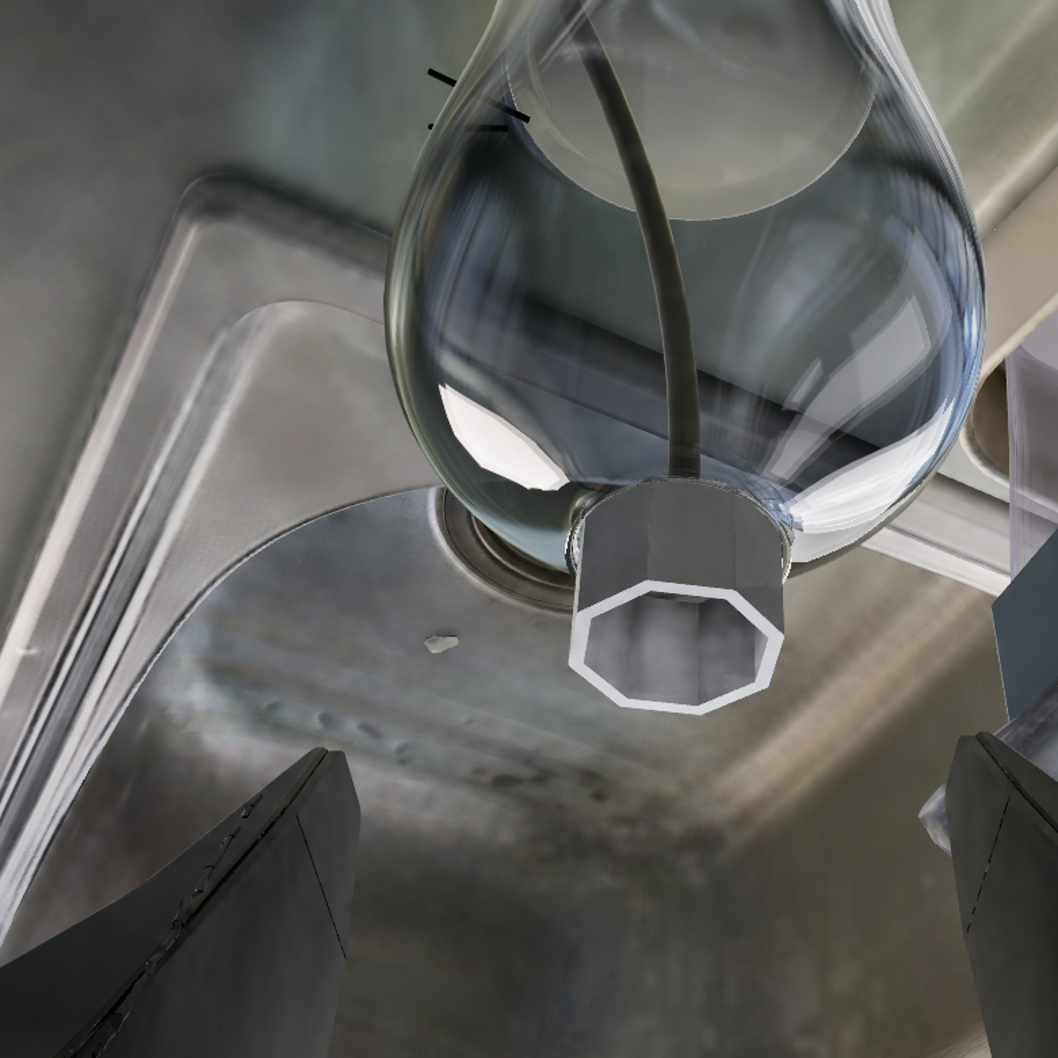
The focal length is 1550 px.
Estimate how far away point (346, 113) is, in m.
0.24
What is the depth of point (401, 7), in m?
0.23
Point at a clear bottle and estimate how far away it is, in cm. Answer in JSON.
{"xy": [617, 384], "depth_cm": 15.4}
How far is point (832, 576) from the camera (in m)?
0.59
